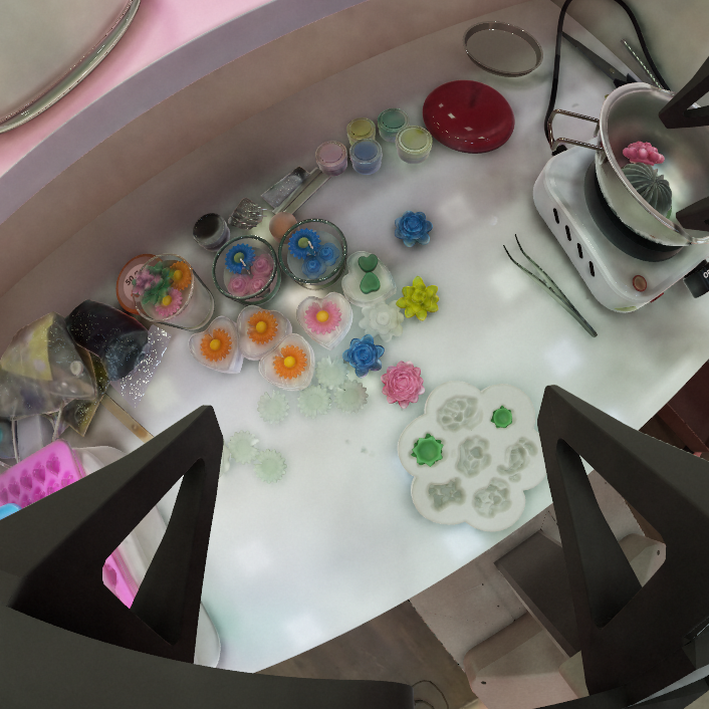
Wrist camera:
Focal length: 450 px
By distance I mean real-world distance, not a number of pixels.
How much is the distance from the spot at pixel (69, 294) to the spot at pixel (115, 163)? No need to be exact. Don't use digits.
Fifteen centimetres.
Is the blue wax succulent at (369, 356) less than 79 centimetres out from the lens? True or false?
True.
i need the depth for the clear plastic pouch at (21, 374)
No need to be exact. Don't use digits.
Thirty-five centimetres.
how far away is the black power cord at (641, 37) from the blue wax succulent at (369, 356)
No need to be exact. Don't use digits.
Forty-eight centimetres.
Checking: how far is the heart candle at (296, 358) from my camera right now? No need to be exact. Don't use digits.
Thirty-six centimetres.
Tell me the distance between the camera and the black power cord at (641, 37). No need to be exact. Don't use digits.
Thirty-five centimetres.
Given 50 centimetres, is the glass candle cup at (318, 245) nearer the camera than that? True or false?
True.
